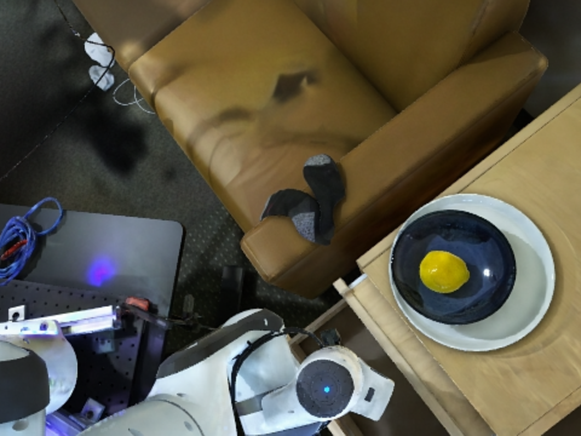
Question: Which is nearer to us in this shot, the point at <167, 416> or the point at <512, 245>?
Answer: The point at <167, 416>

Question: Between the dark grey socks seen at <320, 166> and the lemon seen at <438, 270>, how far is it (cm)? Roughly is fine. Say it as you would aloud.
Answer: Thirty-one centimetres

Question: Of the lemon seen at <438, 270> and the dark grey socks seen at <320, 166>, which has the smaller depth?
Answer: The lemon

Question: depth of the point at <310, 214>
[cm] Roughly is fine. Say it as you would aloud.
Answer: Ninety-three centimetres

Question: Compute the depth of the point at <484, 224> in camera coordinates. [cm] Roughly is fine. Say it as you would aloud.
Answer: Seventy-seven centimetres

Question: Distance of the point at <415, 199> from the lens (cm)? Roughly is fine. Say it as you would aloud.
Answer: One hundred twenty centimetres

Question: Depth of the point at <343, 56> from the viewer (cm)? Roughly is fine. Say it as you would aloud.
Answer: One hundred twenty-nine centimetres

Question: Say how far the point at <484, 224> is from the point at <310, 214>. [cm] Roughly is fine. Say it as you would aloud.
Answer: Thirty-two centimetres

